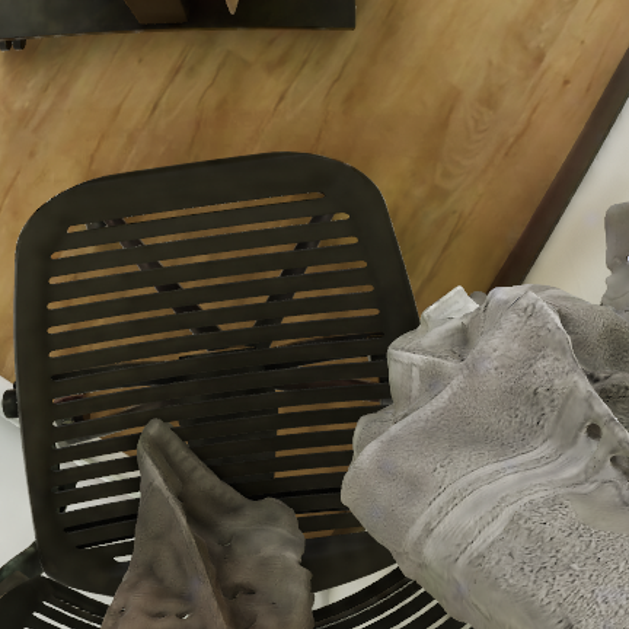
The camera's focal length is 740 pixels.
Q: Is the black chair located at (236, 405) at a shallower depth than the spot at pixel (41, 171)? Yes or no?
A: Yes
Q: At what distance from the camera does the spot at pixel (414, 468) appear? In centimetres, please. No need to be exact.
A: Its depth is about 52 centimetres.
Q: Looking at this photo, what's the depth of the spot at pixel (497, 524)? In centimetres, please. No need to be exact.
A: Roughly 43 centimetres from the viewpoint.
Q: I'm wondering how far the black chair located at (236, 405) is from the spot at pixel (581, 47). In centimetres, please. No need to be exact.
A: Best guess: 90 centimetres.
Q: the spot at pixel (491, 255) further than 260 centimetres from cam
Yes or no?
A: No
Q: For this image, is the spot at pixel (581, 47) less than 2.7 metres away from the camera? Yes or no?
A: Yes
